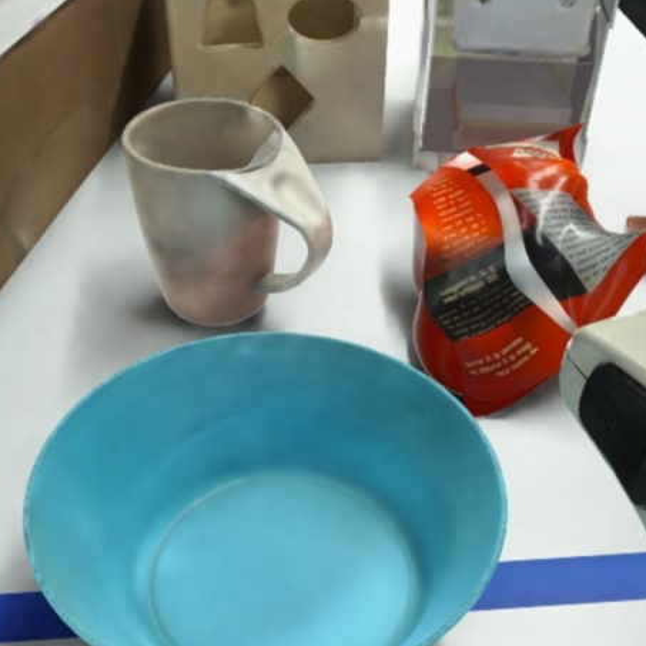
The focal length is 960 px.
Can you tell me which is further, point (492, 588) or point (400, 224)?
point (400, 224)

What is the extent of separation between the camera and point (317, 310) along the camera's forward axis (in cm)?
54.9

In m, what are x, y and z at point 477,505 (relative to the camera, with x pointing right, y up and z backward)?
(0.059, -0.070, -0.365)

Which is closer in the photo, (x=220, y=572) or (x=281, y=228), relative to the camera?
(x=220, y=572)

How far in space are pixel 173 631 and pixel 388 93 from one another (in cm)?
51.1

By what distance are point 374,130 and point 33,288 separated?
25.6cm

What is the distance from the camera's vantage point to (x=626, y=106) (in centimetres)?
75.7

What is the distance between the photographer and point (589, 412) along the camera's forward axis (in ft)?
0.669

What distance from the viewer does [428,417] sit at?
401mm

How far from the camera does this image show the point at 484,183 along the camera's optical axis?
1.674 ft

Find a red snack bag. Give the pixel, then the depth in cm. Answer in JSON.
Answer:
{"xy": [491, 304], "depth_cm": 49.1}

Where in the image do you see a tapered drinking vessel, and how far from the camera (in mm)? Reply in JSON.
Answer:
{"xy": [228, 160], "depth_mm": 541}

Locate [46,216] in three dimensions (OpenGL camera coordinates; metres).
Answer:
(-0.174, 0.067, -0.608)

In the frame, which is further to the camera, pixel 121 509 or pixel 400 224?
pixel 400 224

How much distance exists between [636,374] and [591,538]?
0.253m

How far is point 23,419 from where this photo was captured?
47.6cm

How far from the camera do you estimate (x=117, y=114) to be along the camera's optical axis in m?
0.702

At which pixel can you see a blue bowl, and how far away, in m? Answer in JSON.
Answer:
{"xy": [265, 461], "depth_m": 0.441}

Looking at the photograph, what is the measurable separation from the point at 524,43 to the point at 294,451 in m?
0.319

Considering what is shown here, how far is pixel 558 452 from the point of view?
462 mm
